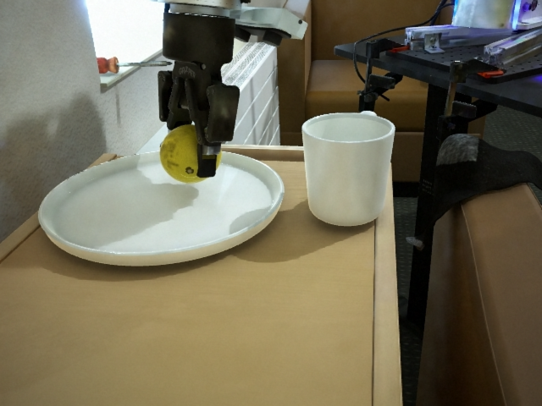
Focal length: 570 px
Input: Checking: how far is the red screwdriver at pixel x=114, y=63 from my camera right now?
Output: Approximately 102.9 cm.
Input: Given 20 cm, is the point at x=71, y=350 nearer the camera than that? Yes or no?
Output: no
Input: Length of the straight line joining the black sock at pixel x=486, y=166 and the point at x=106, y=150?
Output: About 64.2 cm, straight-line.
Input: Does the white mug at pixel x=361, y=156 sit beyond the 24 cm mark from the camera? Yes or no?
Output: yes
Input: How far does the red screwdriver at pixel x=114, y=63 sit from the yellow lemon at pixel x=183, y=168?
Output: I'd say 49.9 cm.
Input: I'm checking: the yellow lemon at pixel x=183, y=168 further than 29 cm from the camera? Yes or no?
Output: yes
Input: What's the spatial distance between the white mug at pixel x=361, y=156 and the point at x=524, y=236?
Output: Close to 22.7 cm.
